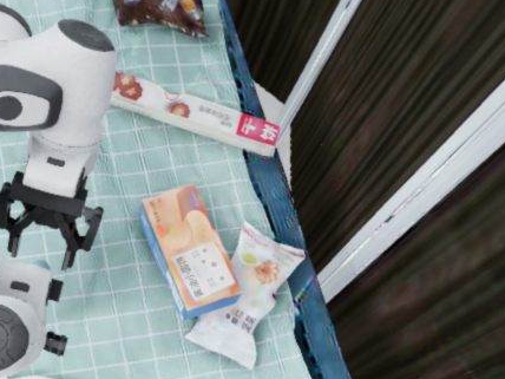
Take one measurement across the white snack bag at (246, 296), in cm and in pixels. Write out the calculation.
True span ≈ 19.8 cm
Endpoints: (218, 353), (274, 241)
Span in the image = √((274 − 218)² + (353 − 241)²) = 125 px
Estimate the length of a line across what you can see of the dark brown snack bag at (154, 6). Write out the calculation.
True span ≈ 16.2 cm
Endpoints: (112, 0), (204, 15)
Span in the image = √((204 − 112)² + (15 − 0)²) = 93 px
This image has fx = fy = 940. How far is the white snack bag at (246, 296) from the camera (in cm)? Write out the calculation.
Distance = focal length × true span ÷ span in the image = 940 × 19.8 ÷ 125 = 148.9 cm
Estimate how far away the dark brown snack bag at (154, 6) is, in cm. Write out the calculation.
Distance = focal length × true span ÷ span in the image = 940 × 16.2 ÷ 93 = 163.7 cm
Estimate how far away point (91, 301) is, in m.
1.46
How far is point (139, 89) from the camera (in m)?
1.54
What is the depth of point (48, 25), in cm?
160.2
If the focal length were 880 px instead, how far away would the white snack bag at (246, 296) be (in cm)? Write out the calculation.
Distance = focal length × true span ÷ span in the image = 880 × 19.8 ÷ 125 = 139.4 cm
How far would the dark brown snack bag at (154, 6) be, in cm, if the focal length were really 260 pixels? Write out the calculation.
Distance = focal length × true span ÷ span in the image = 260 × 16.2 ÷ 93 = 45.3 cm
